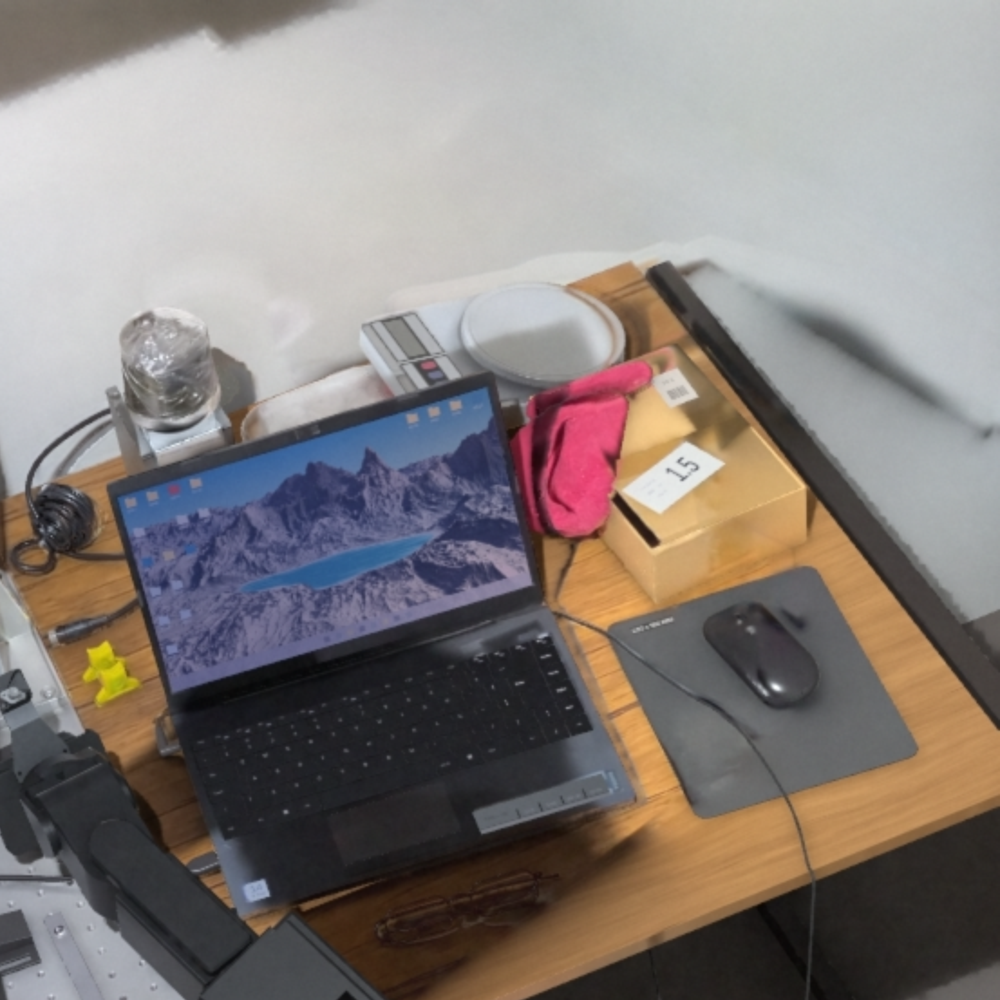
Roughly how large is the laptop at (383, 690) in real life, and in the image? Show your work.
Real size: about 37.0 cm
Edge pixels: (303, 423), (435, 863)
Apparent size = sqrt((435 - 303)^2 + (863 - 423)^2) = 459 px
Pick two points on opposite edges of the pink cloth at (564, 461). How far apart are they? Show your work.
Real size: about 14.6 cm
Edge pixels: (543, 533), (591, 374)
Apparent size = sqrt((591 - 543)^2 + (533 - 374)^2) = 166 px
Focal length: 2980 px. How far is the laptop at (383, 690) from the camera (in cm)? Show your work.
Depth = focal length * real size / apparent size = 2980 * 37.0 / 459 = 240.2 cm
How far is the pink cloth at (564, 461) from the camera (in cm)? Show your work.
Depth = focal length * real size / apparent size = 2980 * 14.6 / 166 = 262.1 cm
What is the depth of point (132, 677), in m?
2.523
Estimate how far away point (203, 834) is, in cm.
239.6
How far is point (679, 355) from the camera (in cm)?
255.8
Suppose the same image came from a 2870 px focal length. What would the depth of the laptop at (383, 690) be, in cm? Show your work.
Depth = focal length * real size / apparent size = 2870 * 37.0 / 459 = 231.4 cm
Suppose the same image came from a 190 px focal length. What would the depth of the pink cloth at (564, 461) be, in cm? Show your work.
Depth = focal length * real size / apparent size = 190 * 14.6 / 166 = 16.7 cm
